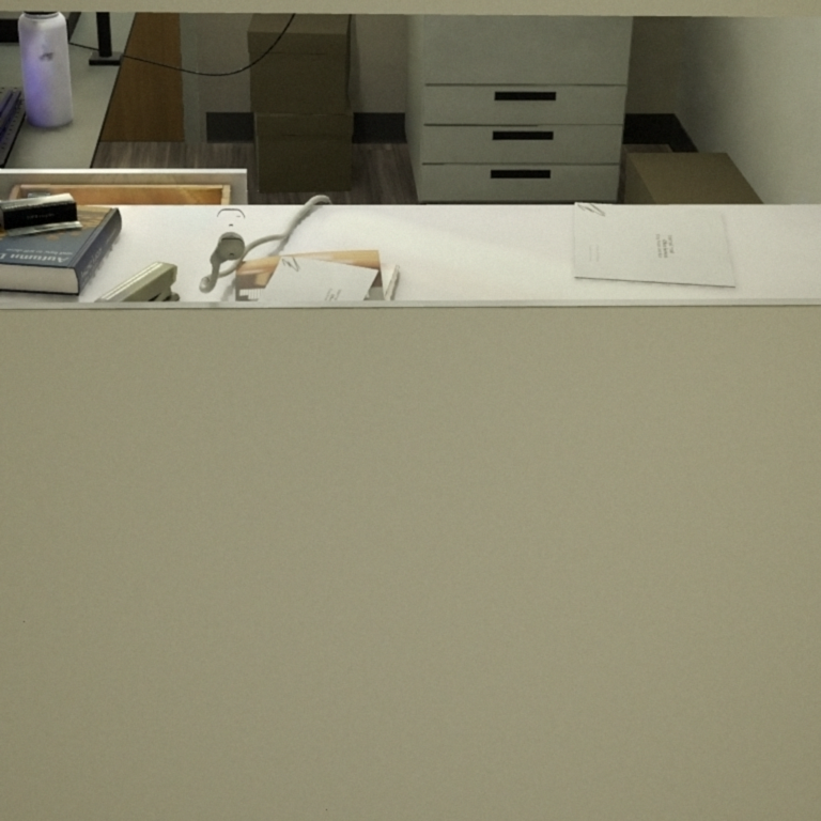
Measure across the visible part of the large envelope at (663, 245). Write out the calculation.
Physical size: about 23.7 cm
Edge pixels: (574, 240), (727, 249)
Size in pixels = sqrt((727 - 574)^2 + (249 - 240)^2) = 153 px
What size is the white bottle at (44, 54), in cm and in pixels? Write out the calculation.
Physical size: about 21.5 cm
Edge pixels: (41, 15), (50, 128)
Size in pixels = sqrt((50 - 41)^2 + (128 - 15)^2) = 113 px
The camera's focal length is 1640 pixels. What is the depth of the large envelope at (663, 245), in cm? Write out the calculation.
Depth = focal length * physical size / size in pixels = 1640 * 23.7 / 153 = 254.0 cm
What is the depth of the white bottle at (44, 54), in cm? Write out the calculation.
Depth = focal length * physical size / size in pixels = 1640 * 21.5 / 113 = 312.0 cm
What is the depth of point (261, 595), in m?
2.273
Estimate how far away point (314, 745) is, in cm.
240.8
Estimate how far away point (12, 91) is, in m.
3.242
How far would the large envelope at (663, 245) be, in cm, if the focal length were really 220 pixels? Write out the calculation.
Depth = focal length * physical size / size in pixels = 220 * 23.7 / 153 = 34.1 cm
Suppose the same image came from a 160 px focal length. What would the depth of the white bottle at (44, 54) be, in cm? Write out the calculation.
Depth = focal length * physical size / size in pixels = 160 * 21.5 / 113 = 30.4 cm
